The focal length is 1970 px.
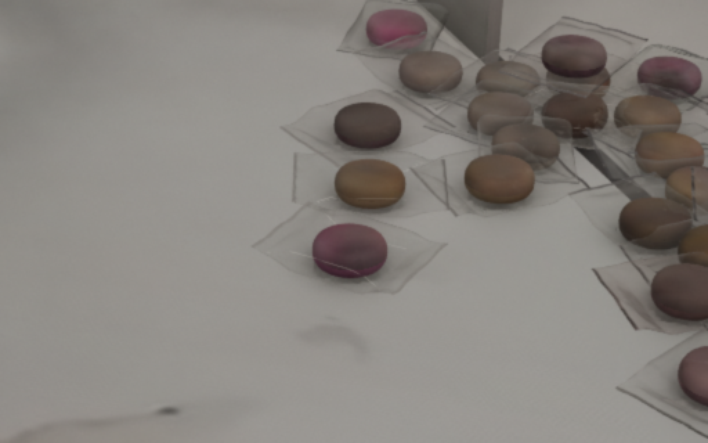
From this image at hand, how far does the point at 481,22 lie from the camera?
1.307 meters

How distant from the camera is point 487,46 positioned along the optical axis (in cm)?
130.7

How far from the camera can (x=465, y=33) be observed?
4.375 feet

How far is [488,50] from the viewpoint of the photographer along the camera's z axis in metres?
1.309

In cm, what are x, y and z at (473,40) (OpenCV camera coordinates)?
(8.0, -12.1, 132.3)

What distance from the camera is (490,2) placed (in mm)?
1290

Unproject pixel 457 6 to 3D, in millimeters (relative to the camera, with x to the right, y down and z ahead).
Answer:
(70, -146, 1338)

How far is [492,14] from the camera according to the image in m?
1.296

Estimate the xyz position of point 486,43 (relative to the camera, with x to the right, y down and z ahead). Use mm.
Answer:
(87, -118, 1306)

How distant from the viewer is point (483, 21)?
130.4 cm

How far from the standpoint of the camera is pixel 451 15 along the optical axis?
4.427ft

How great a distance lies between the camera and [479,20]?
1.310m
